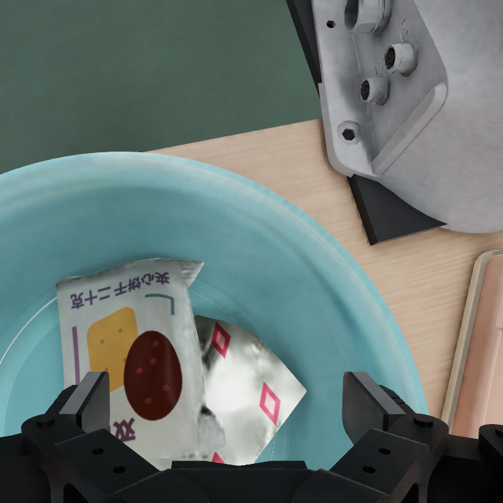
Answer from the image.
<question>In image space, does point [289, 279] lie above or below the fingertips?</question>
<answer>In the image, point [289, 279] is above the fingertips.</answer>
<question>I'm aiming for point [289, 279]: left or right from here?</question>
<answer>Confirmed: right.</answer>
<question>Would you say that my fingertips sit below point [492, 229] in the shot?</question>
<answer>Yes.</answer>
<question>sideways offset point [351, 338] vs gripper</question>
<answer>Best guess: 5.5 cm right.</answer>
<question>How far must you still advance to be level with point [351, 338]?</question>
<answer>Around 2.5 cm forward.</answer>
